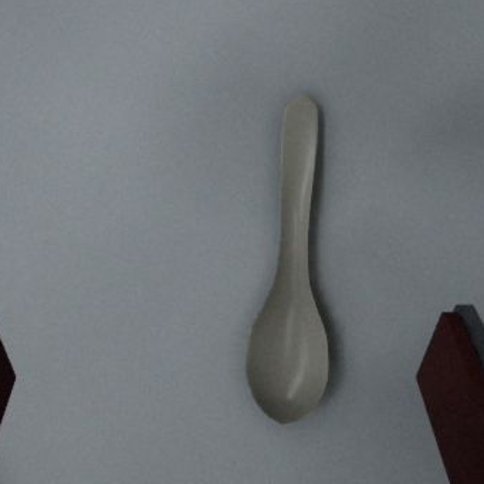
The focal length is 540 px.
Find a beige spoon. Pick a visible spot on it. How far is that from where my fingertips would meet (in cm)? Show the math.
Where the fingertips would meet: pixel (215, 344), depth ≈ 11.8 cm
Beige spoon: pixel (277, 359), depth ≈ 24.8 cm
Forward = object depth − fingertip depth = 24.8 − 11.8 = 13.0 cm
Right of the fingertips ≈ 2.7 cm
Down from the fingertips ≈ 3.5 cm
Total distance = √(forward² + right² + down²) = √(13.0² + 2.7² + 3.5²) = 13.7 cm
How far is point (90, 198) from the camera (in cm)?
25.9
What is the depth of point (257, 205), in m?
0.238
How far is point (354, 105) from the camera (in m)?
0.217
